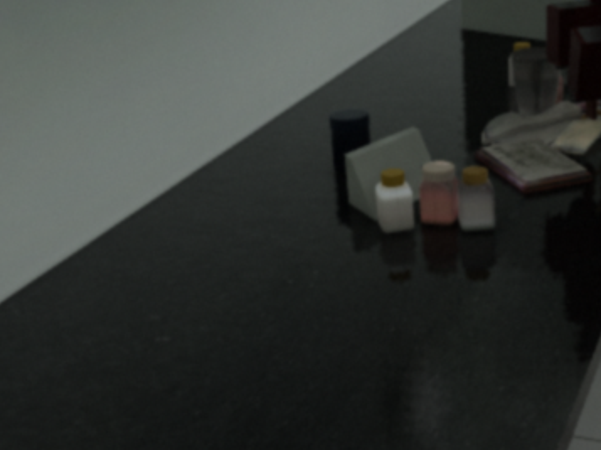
From the lens, the point at (x=482, y=4) is about 198 cm away.
The distance from the camera to the clear square bottle at (x=477, y=198) is 110 cm.
Relative to the camera, the brown edged flat case at (x=517, y=159) sits at a depth of 128 cm.
